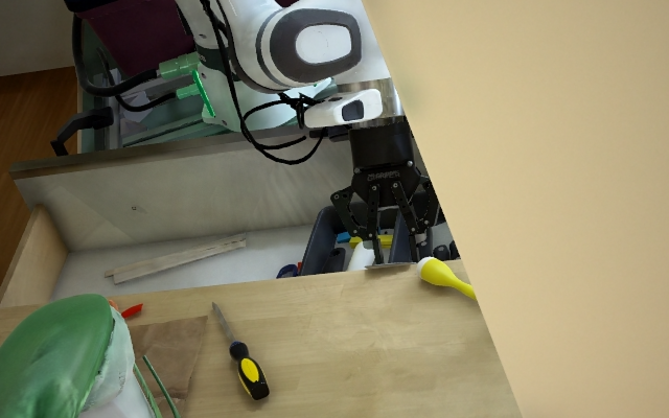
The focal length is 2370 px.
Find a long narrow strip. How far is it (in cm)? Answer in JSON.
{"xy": [223, 242], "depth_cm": 320.5}
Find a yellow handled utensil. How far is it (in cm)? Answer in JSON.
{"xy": [434, 273], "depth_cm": 268.8}
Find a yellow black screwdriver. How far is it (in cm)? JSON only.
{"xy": [246, 373], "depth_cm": 265.4}
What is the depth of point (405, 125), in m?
2.818
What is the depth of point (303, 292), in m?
2.773
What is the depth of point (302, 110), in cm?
290.0
